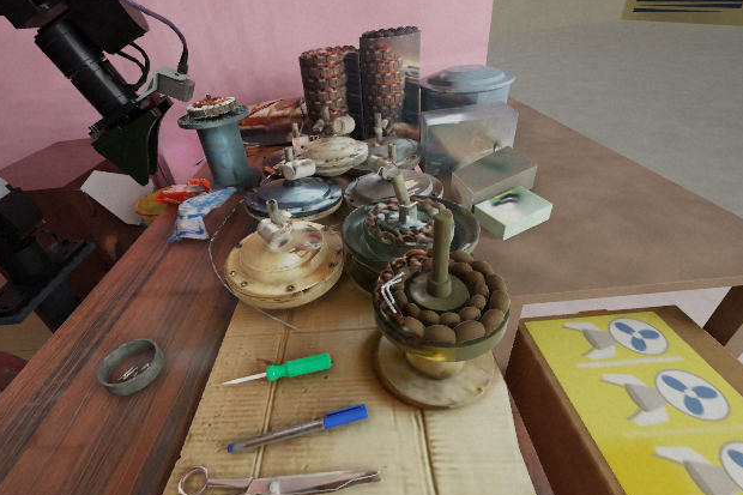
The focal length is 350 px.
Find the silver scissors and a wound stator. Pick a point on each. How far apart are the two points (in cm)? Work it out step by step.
Silver scissors: pixel (312, 483), depth ≈ 30.5 cm
Wound stator: pixel (436, 287), depth ≈ 33.0 cm
Gap in the image plane ≈ 20.7 cm
Depth gap = 33.0 - 30.5 = 2.5 cm
Total distance = sqrt(gap in the image plane^2 + depth gap^2) = sqrt(20.7^2 + 2.5^2) = 20.9 cm
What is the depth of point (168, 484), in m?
0.323
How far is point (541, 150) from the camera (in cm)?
85.7
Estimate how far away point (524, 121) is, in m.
1.043
